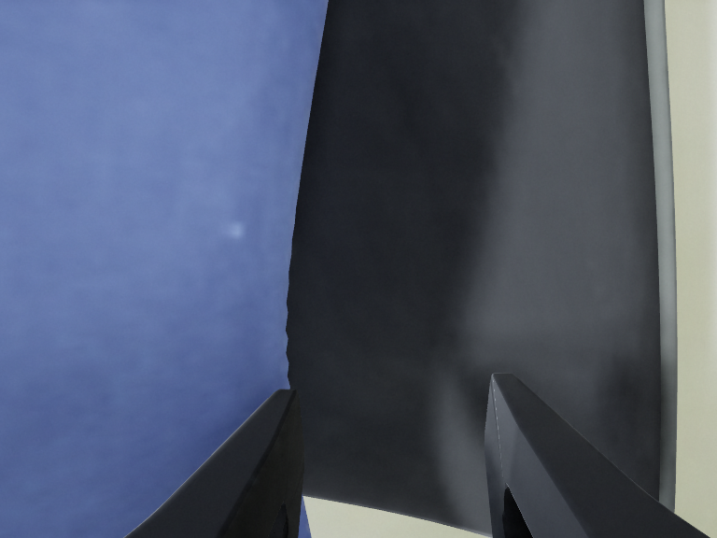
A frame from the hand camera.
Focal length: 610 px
How far into the scene is the point at [637, 64], counting from the camera? [inches]
about 4.1 inches

Find the distance between the point at [600, 24] and the camera. [inches]
about 3.9 inches

Let me know the depth of the point at [483, 528]. [inches]
about 6.0 inches

How far back from the lens is the point at [444, 204]? [inches]
about 4.3 inches

Estimate depth: the point at [445, 302]. [inches]
about 4.6 inches

Quick sanity check: the point at [367, 76] more than 6 inches out from the camera?
nope

depth from camera for the point at [313, 390]
[inches]
about 5.3 inches

